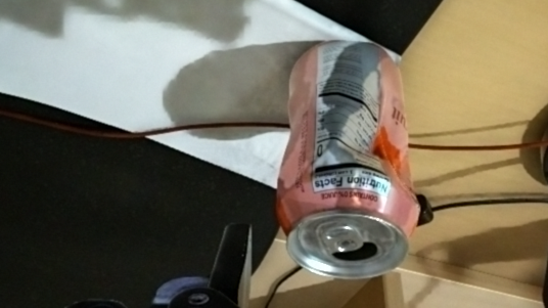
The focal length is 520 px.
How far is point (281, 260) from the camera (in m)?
0.44
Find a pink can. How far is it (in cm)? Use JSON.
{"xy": [362, 214], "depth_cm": 21.2}
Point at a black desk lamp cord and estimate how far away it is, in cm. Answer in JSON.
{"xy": [454, 205], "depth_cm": 39.8}
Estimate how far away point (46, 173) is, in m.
0.37
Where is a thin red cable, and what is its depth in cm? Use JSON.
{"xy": [110, 135], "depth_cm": 34.5}
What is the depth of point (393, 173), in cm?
23.2
